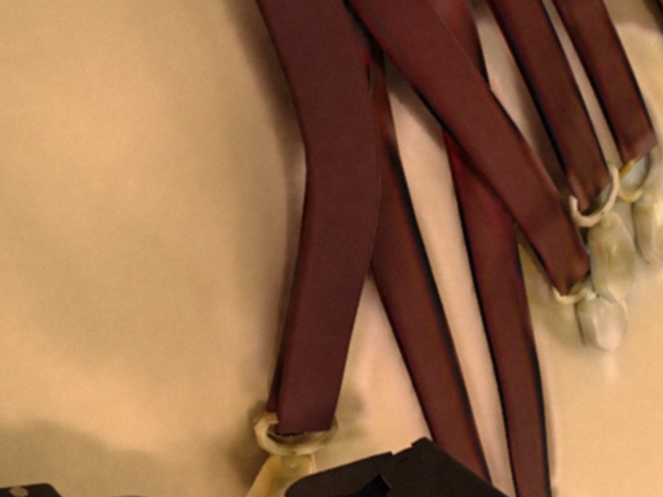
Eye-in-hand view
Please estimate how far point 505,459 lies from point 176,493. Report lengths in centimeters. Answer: 12.6 centimeters
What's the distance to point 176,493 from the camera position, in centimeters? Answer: 16.0 centimeters
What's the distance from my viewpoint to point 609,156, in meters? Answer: 0.161 meters
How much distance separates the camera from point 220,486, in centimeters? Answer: 16.3 centimeters
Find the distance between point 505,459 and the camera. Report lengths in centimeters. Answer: 20.2 centimeters
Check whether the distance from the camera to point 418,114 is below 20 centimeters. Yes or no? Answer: yes
